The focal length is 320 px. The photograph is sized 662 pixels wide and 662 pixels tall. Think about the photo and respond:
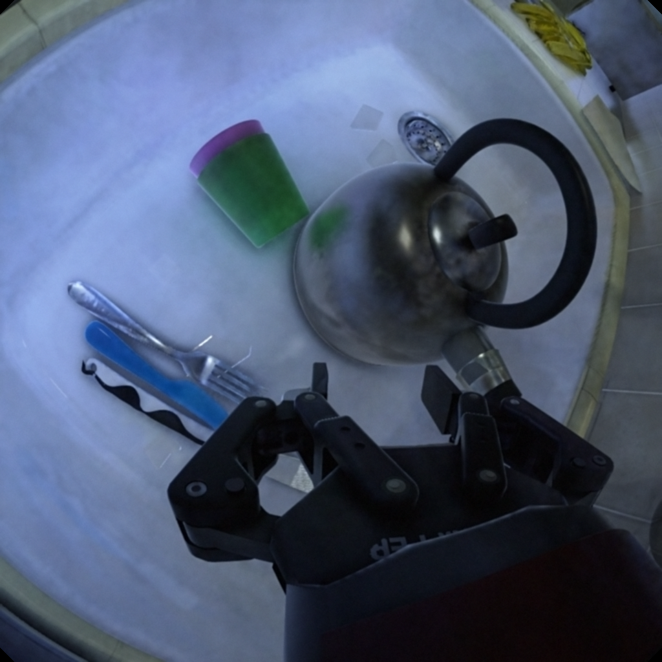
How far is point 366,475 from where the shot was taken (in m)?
0.071

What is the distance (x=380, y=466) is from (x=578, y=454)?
2.80 inches

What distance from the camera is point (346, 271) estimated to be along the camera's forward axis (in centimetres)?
21.6

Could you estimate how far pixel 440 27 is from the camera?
0.976 ft

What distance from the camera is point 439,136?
0.402m

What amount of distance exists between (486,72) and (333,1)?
0.823 ft

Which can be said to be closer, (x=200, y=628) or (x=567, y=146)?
(x=200, y=628)

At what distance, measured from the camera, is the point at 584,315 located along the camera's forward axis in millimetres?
265

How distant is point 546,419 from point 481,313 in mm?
111

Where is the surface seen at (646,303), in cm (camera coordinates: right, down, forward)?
(34.2, -3.0, 22.0)

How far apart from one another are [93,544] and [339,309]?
249 millimetres

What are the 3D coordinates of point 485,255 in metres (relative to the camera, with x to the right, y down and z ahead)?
(0.111, -0.054, 0.205)

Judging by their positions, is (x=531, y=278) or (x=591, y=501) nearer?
(x=591, y=501)

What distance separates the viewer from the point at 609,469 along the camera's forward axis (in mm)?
67

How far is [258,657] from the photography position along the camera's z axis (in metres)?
0.134

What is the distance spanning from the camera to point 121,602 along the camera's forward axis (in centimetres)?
10.7

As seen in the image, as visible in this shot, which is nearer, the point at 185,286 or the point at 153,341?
the point at 153,341
